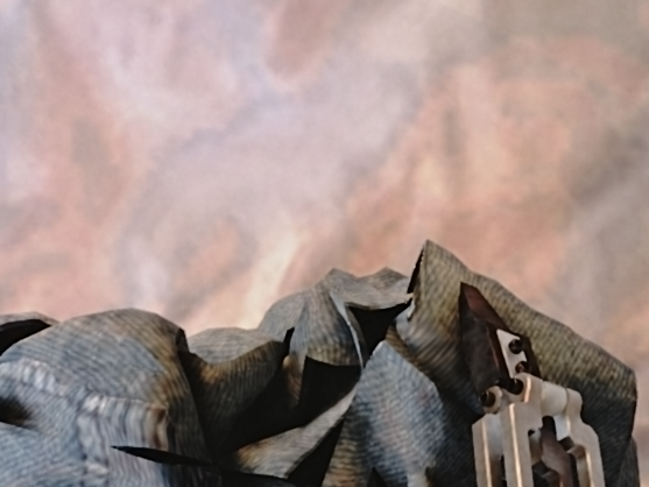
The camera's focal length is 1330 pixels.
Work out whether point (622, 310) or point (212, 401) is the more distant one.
Point (622, 310)
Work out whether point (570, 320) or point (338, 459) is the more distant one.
Point (570, 320)
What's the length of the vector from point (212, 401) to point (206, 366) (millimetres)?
Roughly 13 mm
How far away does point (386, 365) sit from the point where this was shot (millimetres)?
Roughly 460 mm
